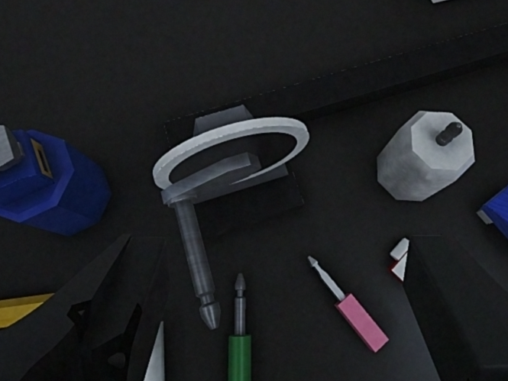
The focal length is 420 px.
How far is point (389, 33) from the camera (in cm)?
36.7
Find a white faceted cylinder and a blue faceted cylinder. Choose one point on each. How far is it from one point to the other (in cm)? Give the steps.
White faceted cylinder: pixel (412, 148), depth ≈ 25.6 cm
Blue faceted cylinder: pixel (66, 177), depth ≈ 25.3 cm
Gap in the image plane ≈ 21.0 cm
Depth gap = 25.6 − 25.3 = 0.3 cm
Total distance = √(gap in the image plane² + depth gap²) = √(21.0² + 0.3²) = 21.0 cm
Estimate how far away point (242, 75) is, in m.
0.352
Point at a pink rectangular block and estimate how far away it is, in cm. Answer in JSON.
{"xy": [355, 319], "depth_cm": 27.2}
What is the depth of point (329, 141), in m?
0.332
